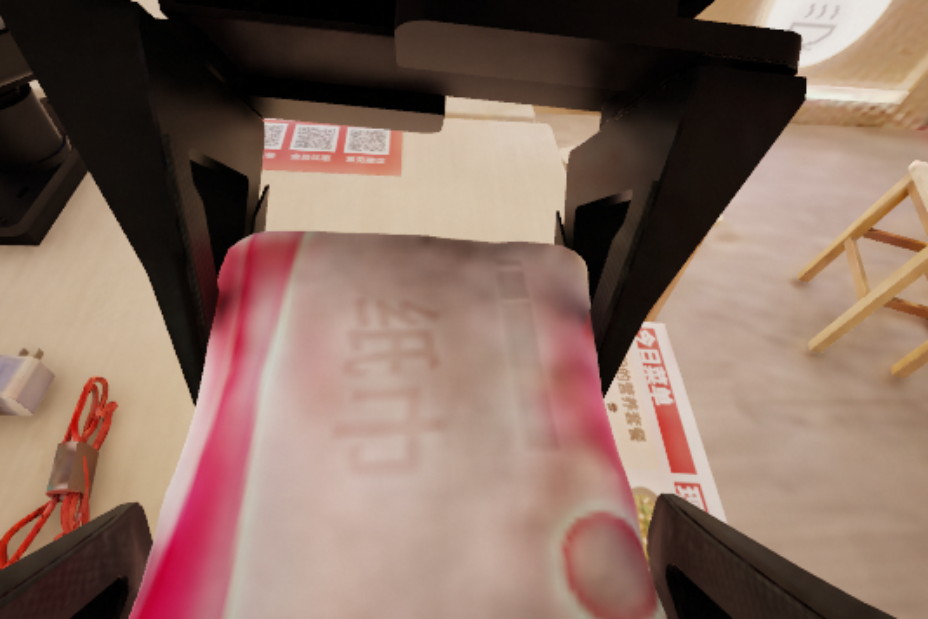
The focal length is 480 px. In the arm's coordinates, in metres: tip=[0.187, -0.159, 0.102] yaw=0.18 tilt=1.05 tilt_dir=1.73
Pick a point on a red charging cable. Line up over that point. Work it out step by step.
Red charging cable: at (70, 479)
Spot straight below the gripper: (401, 566)
Offset right in the picture ≈ -0.196 m
Offset up in the picture ≈ 0.080 m
Picture right, in the arm's axes = (cos(yaw), sin(yaw)) = (cos(0.18), sin(0.18)) = (0.984, 0.179)
Picture up, in the arm's axes = (-sin(yaw), cos(yaw)) = (-0.179, 0.984)
Move = offset right · picture right + offset up · picture up = -0.196 · (0.984, 0.179) + 0.080 · (-0.179, 0.984) = (-0.207, 0.044) m
New position = tip + move = (0.187, -0.159) + (-0.207, 0.044) = (-0.020, -0.115) m
Length of the move = √((-0.207)² + 0.044²) = 0.212 m
Lined up before the move (within 0.02 m)? 0.212 ≥ 0.02, so no
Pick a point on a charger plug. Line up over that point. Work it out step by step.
Charger plug: at (0, 385)
Spot straight below the gripper: (401, 566)
Offset right in the picture ≈ -0.259 m
Offset up in the picture ≈ 0.140 m
Picture right, in the arm's axes = (cos(yaw), sin(yaw)) = (cos(0.18), sin(0.18)) = (0.984, 0.179)
Picture up, in the arm's axes = (-sin(yaw), cos(yaw)) = (-0.179, 0.984)
Move = offset right · picture right + offset up · picture up = -0.259 · (0.984, 0.179) + 0.140 · (-0.179, 0.984) = (-0.280, 0.091) m
New position = tip + move = (0.187, -0.159) + (-0.280, 0.091) = (-0.093, -0.068) m
Length of the move = √((-0.280)² + 0.091²) = 0.294 m
Lined up before the move (within 0.02 m)? 0.294 ≥ 0.02, so no
